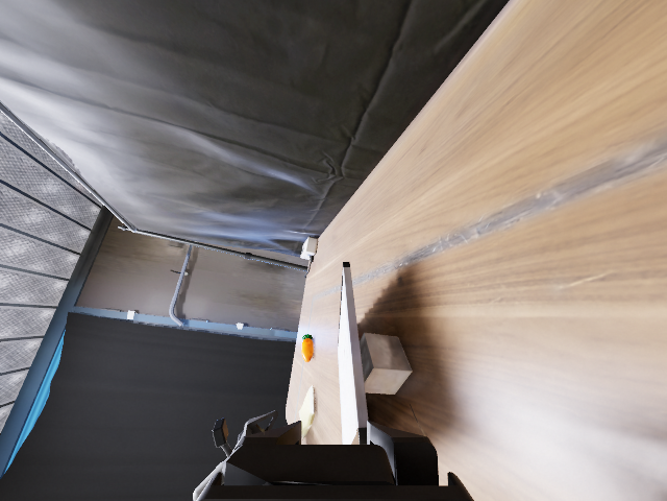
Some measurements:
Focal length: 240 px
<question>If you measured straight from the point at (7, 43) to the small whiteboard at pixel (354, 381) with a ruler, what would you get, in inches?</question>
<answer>31 in</answer>
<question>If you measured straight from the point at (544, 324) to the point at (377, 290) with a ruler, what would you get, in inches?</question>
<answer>11 in</answer>
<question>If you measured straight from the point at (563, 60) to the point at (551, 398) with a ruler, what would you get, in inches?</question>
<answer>10 in</answer>
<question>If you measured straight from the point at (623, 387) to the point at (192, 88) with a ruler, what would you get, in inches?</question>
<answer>25 in</answer>
